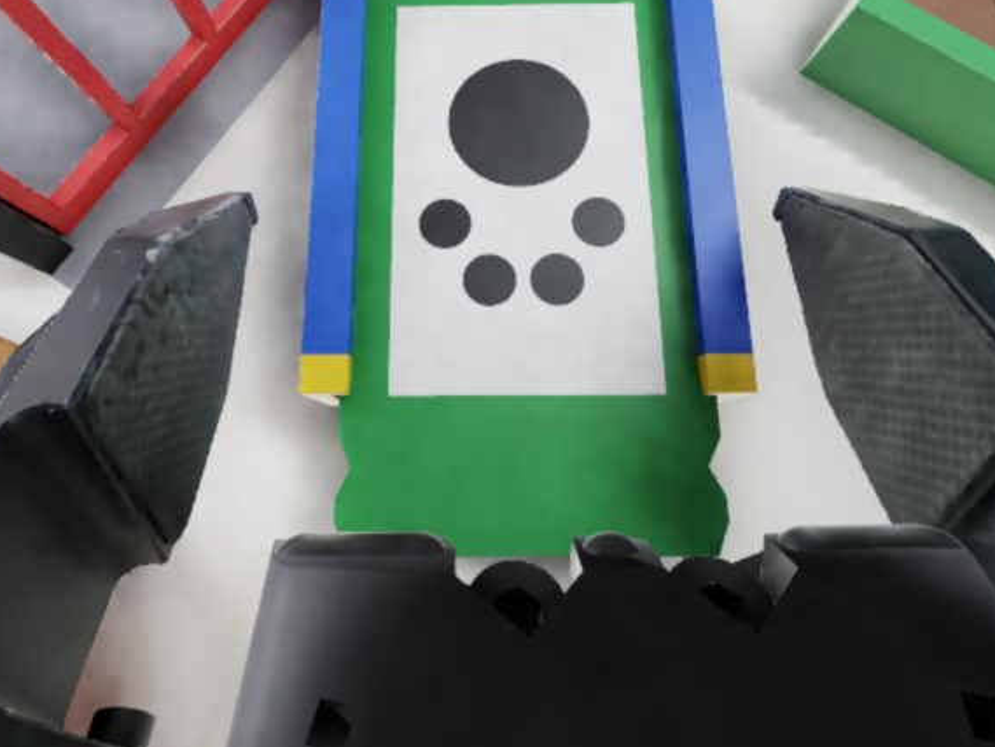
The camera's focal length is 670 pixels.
To bring the tool in line with the spot at pixel [88, 18], nudge it left.
Compared with the fingertips, the spot at pixel [752, 105] sits off to the side by 53 mm right.
The range from the camera to the spot at pixel [752, 105] is 141 mm.
